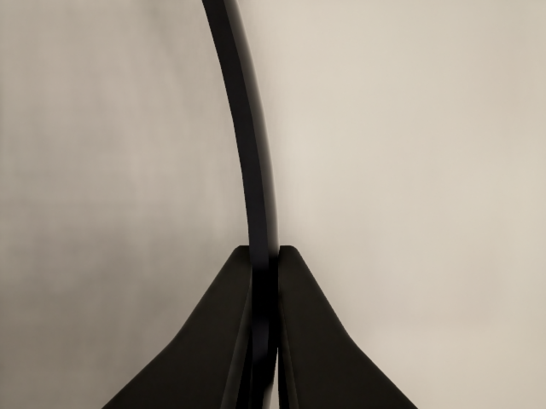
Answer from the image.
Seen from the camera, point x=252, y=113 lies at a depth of 81 millimetres.
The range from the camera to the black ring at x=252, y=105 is 81 millimetres.
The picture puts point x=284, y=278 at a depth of 79 millimetres.
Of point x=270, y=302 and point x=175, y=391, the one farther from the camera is point x=270, y=302.
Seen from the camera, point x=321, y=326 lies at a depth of 65 millimetres.
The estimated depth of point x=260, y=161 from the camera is 82 millimetres.
